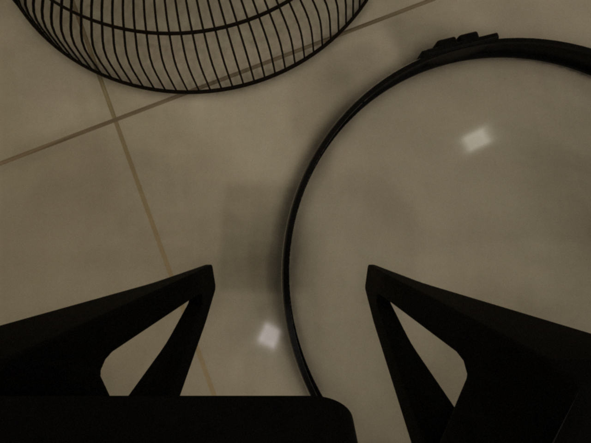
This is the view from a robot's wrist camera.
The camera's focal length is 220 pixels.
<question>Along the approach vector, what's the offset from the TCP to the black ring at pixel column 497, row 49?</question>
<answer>10.5 centimetres</answer>
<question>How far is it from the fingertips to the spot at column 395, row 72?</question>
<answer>15.4 centimetres</answer>
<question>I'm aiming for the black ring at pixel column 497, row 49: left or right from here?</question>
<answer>right</answer>
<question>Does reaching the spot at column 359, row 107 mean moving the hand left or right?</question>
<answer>right</answer>
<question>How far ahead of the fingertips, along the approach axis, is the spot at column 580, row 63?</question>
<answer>10.3 centimetres</answer>
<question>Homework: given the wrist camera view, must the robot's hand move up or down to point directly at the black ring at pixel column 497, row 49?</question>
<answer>up</answer>
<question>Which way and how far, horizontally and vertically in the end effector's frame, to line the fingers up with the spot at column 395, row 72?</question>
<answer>right by 7.2 centimetres, then up by 10.5 centimetres</answer>
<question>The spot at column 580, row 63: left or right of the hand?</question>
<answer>right</answer>
